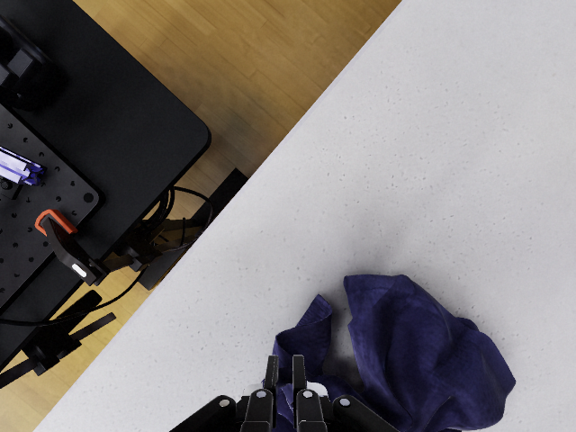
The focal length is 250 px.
Which of point (x=298, y=2) or point (x=519, y=145) is the shorter distance from the camera? Answer in JSON. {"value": "point (x=519, y=145)"}
Measure point (x=112, y=231) to point (x=29, y=123), straight line. I need it in cm. Answer in JSON. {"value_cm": 17.0}
Which is more close to camera, point (x=312, y=256) or point (x=112, y=231)? Answer in JSON. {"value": "point (x=312, y=256)"}
Point (x=519, y=145) is how far from point (x=298, y=2) in cm? Answer in JSON. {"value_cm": 122.5}
How far into the scene is point (x=449, y=15), counting from the camera in cm? Answer in JSON. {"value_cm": 24.8}
Is the camera closer to point (x=29, y=123) than to point (x=284, y=36)? Answer in JSON. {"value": true}
